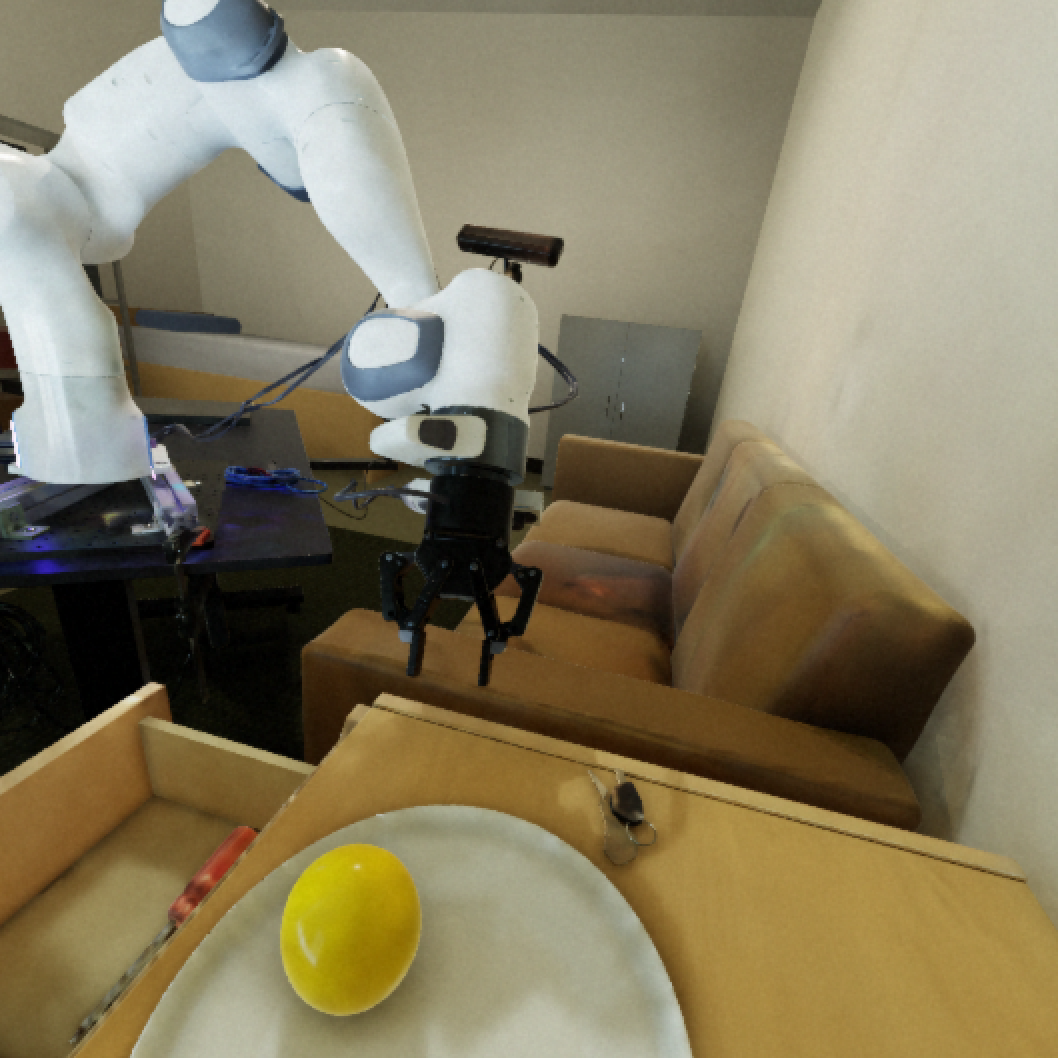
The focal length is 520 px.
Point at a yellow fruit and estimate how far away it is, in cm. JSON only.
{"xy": [335, 943], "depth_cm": 25.0}
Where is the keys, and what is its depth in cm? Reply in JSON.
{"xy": [621, 797], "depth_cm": 41.8}
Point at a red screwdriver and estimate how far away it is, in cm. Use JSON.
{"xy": [239, 837], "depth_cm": 52.1}
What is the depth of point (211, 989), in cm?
27.3
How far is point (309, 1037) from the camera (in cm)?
26.2
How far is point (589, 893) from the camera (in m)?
0.341
